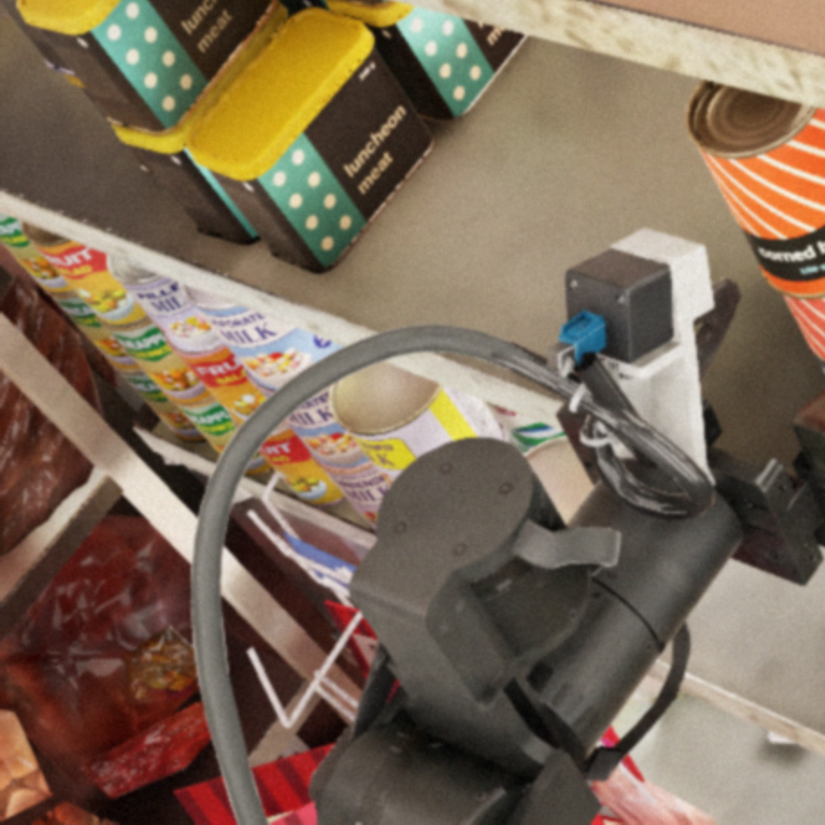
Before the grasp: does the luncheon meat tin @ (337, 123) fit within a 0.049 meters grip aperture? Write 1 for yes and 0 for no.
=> 0
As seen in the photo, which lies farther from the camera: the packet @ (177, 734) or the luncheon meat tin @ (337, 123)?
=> packet
